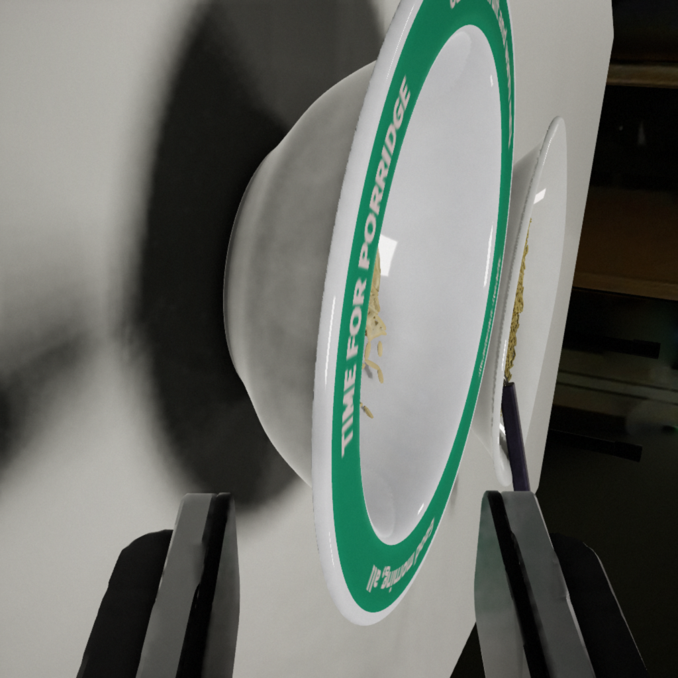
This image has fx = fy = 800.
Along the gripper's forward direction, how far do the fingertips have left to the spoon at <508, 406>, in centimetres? roughly 34.2 cm
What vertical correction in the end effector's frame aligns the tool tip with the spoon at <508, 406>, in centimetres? down by 17.6 cm
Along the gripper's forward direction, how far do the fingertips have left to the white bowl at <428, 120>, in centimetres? roughly 14.8 cm
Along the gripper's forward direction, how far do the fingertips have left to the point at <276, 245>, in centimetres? roughly 6.7 cm
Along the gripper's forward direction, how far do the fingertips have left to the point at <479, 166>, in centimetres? roughly 15.7 cm
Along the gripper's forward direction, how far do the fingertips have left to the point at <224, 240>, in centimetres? roughly 9.1 cm
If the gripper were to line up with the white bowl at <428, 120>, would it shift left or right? right
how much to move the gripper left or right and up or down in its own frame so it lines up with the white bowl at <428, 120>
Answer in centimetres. right by 2.4 cm; up by 3.2 cm
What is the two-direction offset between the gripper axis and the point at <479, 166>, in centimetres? right by 4.1 cm; up by 1.6 cm
